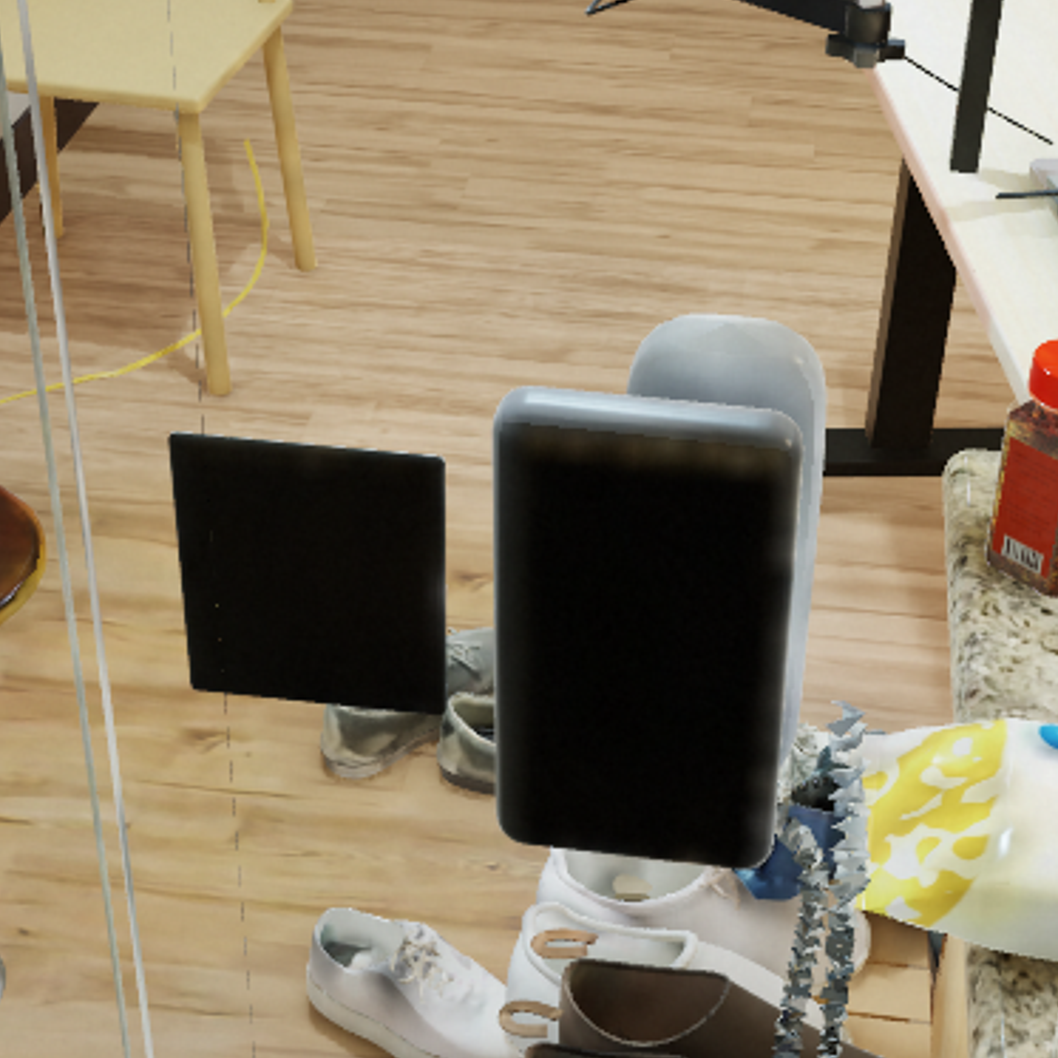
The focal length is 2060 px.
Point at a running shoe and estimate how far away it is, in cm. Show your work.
Location: (409, 974)
Endpoints: (386, 1051), (450, 945)
Span in the image = √((450 - 386)² + (1051 - 945)²) = 124 px
Actual span ≈ 11.8 cm
Depth = focal length × actual span / span in the image = 2060 × 11.8 / 124 = 196.0 cm
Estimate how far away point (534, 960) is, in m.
1.44
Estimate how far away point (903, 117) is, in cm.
210.2
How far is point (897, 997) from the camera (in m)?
1.50
